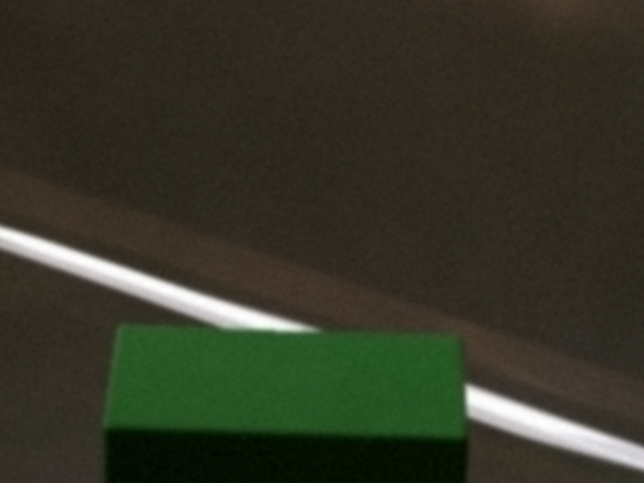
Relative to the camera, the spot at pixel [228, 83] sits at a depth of 48.3cm.
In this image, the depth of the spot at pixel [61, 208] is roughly 50.3cm.
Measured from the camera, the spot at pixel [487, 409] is 46.2cm away.
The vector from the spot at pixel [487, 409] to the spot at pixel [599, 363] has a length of 1.7cm.
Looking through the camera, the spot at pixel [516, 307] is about 46.0cm away.
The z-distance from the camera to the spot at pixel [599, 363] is 45.4cm.
